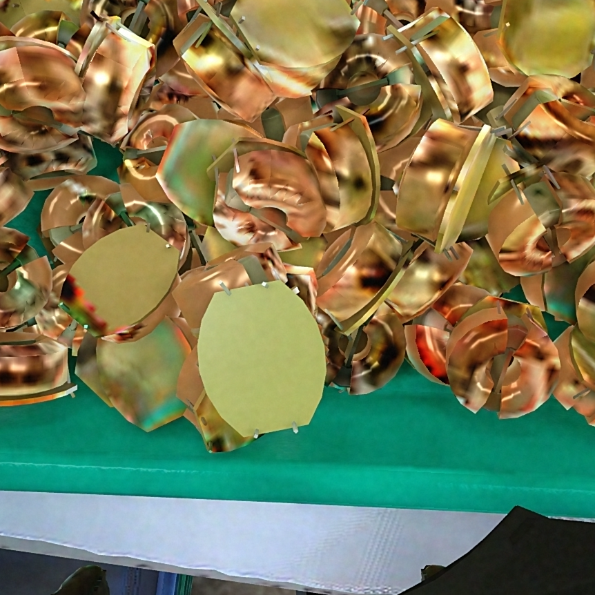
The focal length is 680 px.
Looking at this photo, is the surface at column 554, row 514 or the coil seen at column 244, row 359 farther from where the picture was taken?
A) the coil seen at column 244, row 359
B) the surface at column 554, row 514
B
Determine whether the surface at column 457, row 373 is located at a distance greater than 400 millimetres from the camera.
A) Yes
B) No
B
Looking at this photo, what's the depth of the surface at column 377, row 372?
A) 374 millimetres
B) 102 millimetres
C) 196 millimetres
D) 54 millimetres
C
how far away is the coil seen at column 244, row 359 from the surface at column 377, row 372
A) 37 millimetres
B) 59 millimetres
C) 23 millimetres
B
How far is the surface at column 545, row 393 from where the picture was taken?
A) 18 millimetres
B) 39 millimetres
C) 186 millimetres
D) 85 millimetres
C
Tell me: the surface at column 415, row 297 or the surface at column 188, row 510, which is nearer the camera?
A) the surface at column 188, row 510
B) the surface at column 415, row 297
B
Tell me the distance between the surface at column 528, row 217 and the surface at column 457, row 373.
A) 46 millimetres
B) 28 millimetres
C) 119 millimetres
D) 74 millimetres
A
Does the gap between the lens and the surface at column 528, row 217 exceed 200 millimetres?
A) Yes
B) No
B
